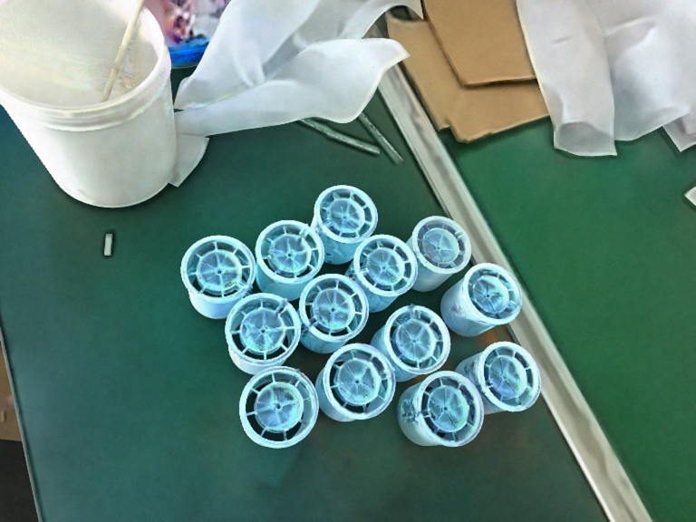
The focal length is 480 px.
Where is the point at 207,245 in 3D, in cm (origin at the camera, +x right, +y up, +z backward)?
(-11.0, 1.2, -37.7)

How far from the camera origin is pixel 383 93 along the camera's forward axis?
538 mm

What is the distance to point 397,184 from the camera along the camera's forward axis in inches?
19.65

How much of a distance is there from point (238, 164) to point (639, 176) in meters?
0.476

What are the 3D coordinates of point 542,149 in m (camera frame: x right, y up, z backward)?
(0.229, 0.132, -0.565)

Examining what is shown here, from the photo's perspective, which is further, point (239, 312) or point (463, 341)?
point (463, 341)

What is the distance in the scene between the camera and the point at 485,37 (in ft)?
1.935

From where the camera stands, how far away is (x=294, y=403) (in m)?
0.350

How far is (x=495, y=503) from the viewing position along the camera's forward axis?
1.303 ft

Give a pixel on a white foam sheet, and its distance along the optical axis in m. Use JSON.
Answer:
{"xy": [284, 82], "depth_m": 0.448}

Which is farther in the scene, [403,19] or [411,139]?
[403,19]

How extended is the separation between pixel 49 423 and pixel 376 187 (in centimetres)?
34.5

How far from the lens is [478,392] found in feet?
1.225

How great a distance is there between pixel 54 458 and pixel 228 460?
121 mm

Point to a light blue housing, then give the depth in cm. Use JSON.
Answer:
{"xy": [217, 275], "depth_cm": 37.4}

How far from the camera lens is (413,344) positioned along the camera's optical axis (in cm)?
38.6

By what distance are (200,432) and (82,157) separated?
0.726ft

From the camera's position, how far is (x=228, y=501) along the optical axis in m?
0.355

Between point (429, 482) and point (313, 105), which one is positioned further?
point (313, 105)
